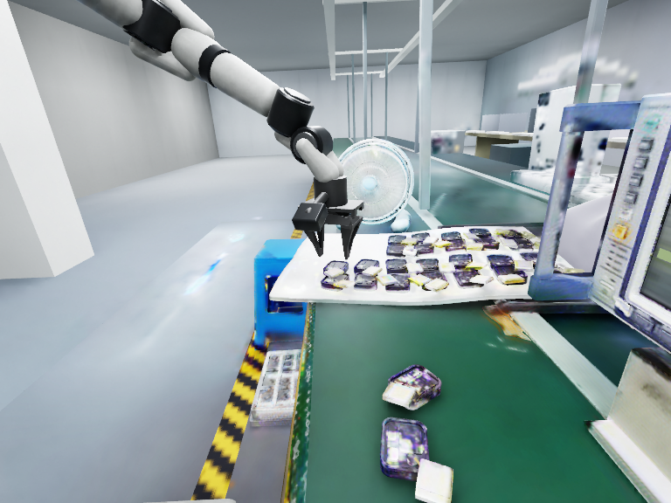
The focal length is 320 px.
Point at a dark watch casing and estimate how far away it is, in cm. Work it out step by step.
Pixel: (333, 272)
Edge pixels: (323, 269), (348, 269)
Apparent span = 348 - 323 = 25 px
Real span ≈ 4.8 cm
Depth = focal length * real span / apparent span = 320 * 4.8 / 25 = 61.4 cm
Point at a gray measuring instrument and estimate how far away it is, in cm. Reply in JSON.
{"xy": [623, 245], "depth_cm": 25.6}
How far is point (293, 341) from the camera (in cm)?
162.6
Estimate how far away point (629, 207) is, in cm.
24.9
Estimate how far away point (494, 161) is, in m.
2.060
